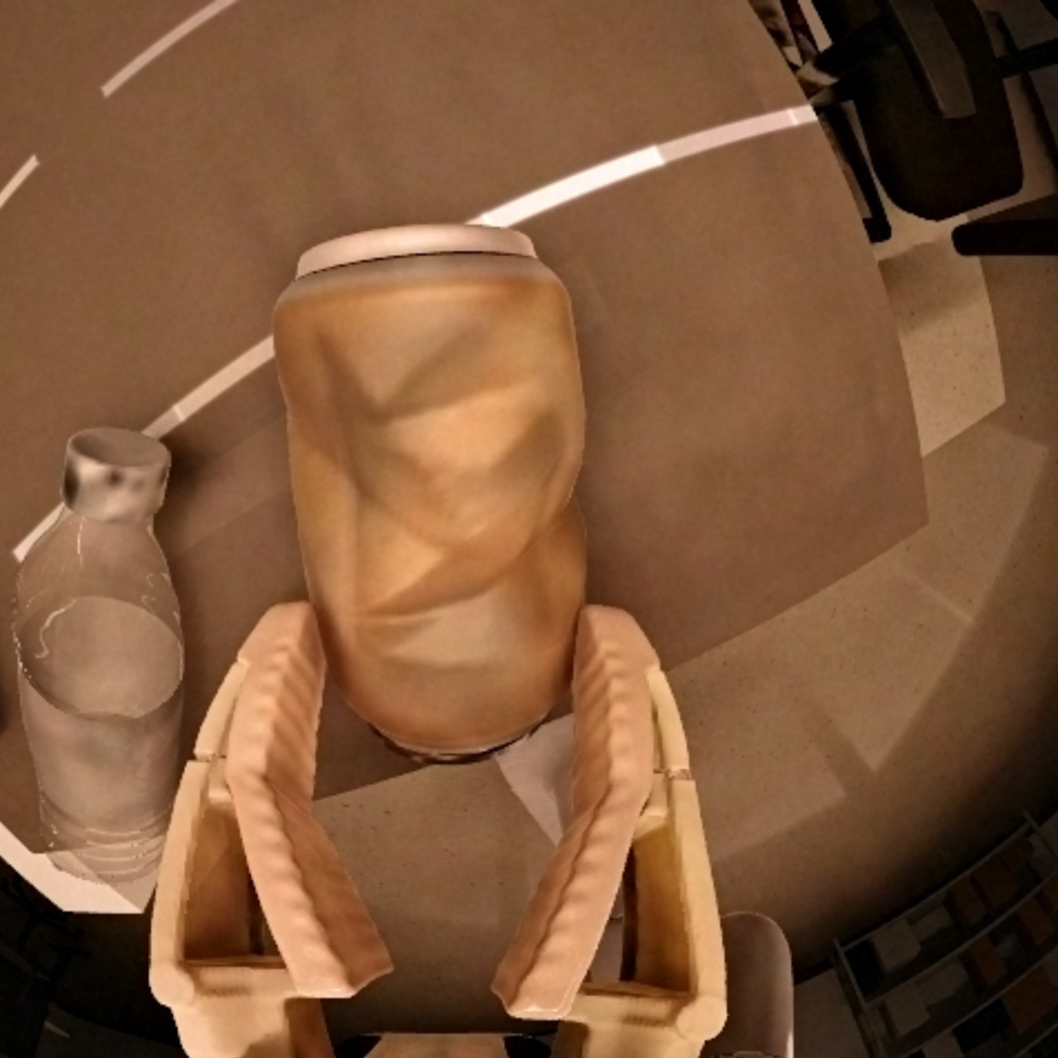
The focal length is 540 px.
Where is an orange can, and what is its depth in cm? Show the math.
Pixel: (450, 625)
Endpoints: (295, 513), (577, 475)
Size in pixels = √((577 - 295)² + (513 - 475)²) = 285 px
Physical size ≈ 6.2 cm
Depth = focal length · physical size / size in pixels = 540 · 6.2 / 285 = 11.7 cm
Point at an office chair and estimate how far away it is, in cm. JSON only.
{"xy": [950, 167], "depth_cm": 38.8}
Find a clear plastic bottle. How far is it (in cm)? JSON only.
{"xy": [78, 627], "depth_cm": 11.3}
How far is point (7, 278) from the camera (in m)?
0.129
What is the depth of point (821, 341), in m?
0.142
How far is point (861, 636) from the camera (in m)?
1.222
